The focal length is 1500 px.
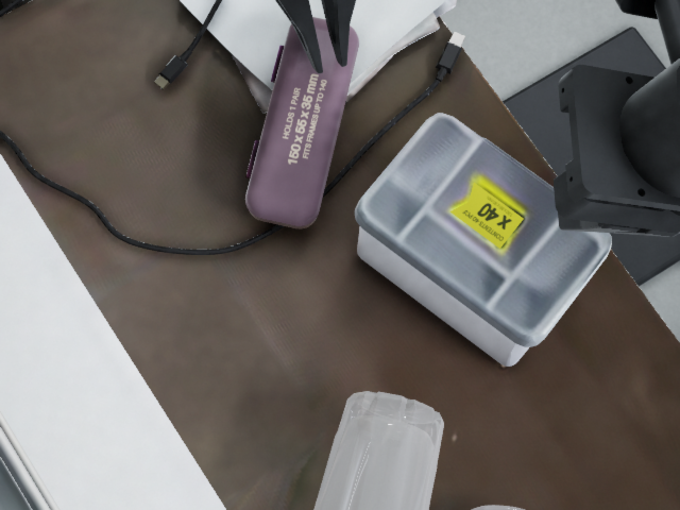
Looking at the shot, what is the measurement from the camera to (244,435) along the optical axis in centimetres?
94.8

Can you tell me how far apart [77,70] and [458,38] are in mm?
263

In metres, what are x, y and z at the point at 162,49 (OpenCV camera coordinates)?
(-0.123, -0.142, 1.031)

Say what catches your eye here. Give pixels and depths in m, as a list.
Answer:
- black charging cable (278, 226): 0.989 m
- plastic box (481, 264): 0.905 m

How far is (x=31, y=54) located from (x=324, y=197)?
0.737 feet

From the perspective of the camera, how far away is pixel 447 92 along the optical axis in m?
1.032

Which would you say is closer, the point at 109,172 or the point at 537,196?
the point at 537,196

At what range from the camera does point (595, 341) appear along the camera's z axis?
0.981 meters

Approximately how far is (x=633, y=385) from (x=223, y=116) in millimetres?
327

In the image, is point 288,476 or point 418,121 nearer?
point 288,476

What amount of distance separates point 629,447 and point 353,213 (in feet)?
0.775

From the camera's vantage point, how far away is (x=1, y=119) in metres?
1.007

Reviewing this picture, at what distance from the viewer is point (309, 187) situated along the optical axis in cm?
96.5

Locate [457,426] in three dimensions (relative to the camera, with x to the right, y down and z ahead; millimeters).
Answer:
(75, 110, 957)

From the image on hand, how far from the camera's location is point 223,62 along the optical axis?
1.030m

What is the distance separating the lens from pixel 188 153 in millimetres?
1007

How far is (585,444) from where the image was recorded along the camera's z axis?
0.958 metres
